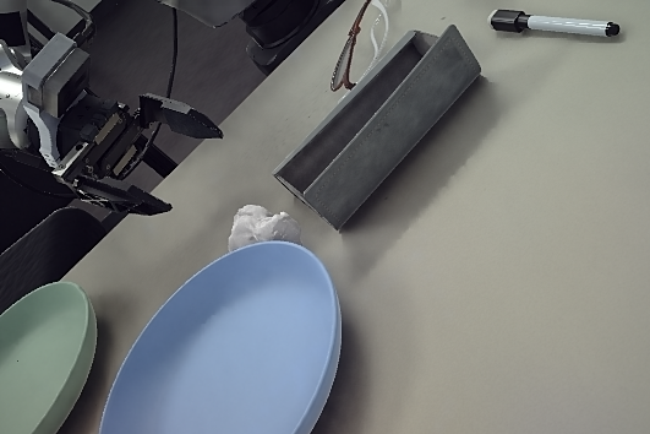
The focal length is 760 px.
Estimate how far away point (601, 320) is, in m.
0.374
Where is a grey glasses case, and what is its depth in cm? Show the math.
Location: (387, 126)
Endpoints: (303, 202), (460, 32)
Apparent size = sqrt((460 - 303)^2 + (202 - 32)^2) = 231 px
Physical size: about 15.6 cm
Distance = focal length * physical size / apparent size = 760 * 15.6 / 231 = 51.3 cm
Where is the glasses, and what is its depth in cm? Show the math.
Location: (344, 70)
Endpoints: (346, 42), (378, 58)
Apparent size = sqrt((378 - 346)^2 + (58 - 42)^2) = 36 px
Physical size: about 3.0 cm
Distance = focal length * physical size / apparent size = 760 * 3.0 / 36 = 63.3 cm
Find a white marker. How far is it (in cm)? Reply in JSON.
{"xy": [507, 20], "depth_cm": 54.6}
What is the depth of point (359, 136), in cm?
49.3
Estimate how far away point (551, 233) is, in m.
0.424
